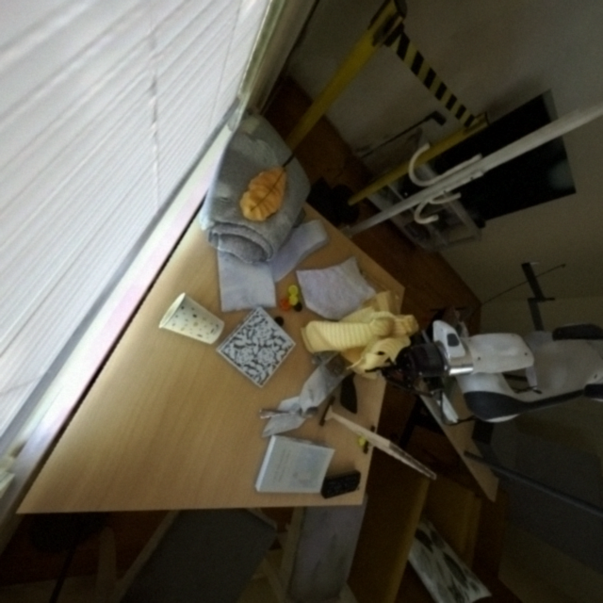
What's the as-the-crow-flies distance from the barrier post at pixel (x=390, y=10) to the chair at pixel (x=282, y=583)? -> The 3D distance between the barrier post at pixel (x=390, y=10) and the chair at pixel (x=282, y=583) comes to 2.15 m.
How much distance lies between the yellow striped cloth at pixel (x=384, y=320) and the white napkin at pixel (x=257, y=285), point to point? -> In the real scene, the yellow striped cloth at pixel (x=384, y=320) and the white napkin at pixel (x=257, y=285) are separated by 0.36 m, point to point.
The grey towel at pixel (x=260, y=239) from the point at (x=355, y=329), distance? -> The estimated distance from the point at (x=355, y=329) to the grey towel at pixel (x=260, y=239) is 0.34 m.
